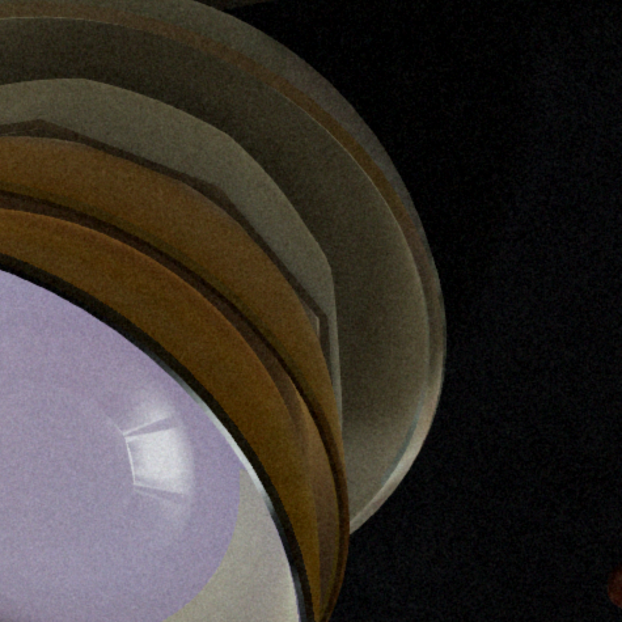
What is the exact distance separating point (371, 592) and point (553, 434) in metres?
0.085

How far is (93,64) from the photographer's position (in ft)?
1.007

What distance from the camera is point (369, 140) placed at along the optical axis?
0.871 ft

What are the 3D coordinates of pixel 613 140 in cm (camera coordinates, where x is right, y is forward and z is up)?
(7.7, 31.7, 4.3)

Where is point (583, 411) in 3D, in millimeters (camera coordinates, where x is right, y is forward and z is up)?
(79, 362, -29)

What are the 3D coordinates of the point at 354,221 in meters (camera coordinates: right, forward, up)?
(0.011, 0.318, 0.022)

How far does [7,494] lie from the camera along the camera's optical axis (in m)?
0.274

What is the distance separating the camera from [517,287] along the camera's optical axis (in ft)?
1.122

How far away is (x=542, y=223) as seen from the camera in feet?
1.087

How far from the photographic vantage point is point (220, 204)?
0.314 meters

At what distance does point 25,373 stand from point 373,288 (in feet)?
0.318

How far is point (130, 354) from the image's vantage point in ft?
0.853

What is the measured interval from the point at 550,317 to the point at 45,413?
0.147 metres

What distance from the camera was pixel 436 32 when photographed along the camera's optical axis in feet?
1.006

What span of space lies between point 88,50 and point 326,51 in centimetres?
5.7

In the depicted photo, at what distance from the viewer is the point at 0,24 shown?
0.951 feet
